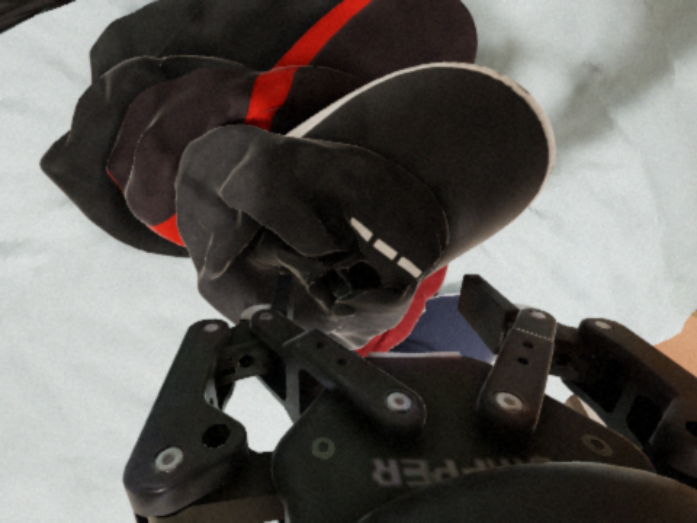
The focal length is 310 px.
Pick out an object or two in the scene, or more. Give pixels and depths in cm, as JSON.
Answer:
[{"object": "black cap", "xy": [468, 125], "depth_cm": 15.8}]

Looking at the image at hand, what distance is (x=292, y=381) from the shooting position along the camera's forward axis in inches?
3.75

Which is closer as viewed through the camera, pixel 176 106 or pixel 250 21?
pixel 176 106

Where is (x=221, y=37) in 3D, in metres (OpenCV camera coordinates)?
(-0.092, -0.160, 0.212)

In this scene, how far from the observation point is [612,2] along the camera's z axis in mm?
293

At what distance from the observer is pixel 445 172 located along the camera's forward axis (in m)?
0.154

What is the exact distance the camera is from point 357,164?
0.478ft

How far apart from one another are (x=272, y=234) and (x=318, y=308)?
0.203 feet

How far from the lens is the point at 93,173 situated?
0.683 ft

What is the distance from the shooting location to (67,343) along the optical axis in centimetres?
28.9

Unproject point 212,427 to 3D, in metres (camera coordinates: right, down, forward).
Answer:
(-0.031, 0.038, 0.067)

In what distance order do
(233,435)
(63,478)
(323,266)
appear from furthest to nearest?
1. (63,478)
2. (323,266)
3. (233,435)

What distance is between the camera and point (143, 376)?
323mm

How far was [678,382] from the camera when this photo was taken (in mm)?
92

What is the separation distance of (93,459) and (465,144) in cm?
50.5

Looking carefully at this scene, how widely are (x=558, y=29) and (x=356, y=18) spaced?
204 mm

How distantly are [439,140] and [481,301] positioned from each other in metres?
0.079

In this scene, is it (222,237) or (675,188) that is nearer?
(222,237)
